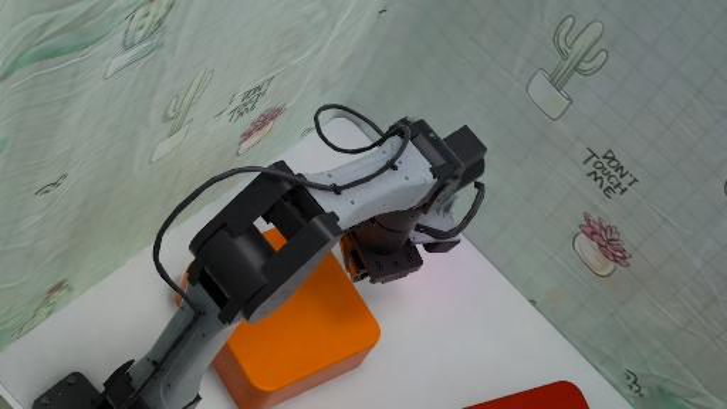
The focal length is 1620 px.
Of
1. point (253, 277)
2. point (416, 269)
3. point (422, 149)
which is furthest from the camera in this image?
point (416, 269)

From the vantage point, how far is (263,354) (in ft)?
5.959

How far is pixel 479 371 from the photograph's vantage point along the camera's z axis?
6.489ft

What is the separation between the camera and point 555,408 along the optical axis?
1.908 meters

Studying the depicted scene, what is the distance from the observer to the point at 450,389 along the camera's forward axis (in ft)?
6.399

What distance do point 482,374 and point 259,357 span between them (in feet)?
1.021

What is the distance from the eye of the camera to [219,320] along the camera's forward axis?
1.509 metres

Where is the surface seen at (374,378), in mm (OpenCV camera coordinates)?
(13, 207, 1923)

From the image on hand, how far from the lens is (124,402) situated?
5.437 ft

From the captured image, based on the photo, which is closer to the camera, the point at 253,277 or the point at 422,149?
the point at 253,277

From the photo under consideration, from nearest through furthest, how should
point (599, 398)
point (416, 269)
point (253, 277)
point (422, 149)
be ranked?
point (253, 277) → point (422, 149) → point (416, 269) → point (599, 398)

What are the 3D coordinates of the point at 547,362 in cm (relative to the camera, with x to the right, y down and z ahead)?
(22.9, 19.7, 201.8)

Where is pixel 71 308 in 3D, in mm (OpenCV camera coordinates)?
(-332, 119, 1840)

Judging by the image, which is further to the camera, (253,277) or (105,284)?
(105,284)

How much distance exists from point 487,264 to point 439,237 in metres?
0.332

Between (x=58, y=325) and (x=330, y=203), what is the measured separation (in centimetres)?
48.5

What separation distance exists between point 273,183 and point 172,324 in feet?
0.652

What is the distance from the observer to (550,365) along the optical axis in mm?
2017

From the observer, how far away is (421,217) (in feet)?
5.892

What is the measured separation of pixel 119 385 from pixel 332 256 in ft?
1.186

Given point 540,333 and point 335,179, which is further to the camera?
point 540,333

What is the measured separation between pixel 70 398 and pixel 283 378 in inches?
9.25

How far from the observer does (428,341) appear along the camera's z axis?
1976 millimetres
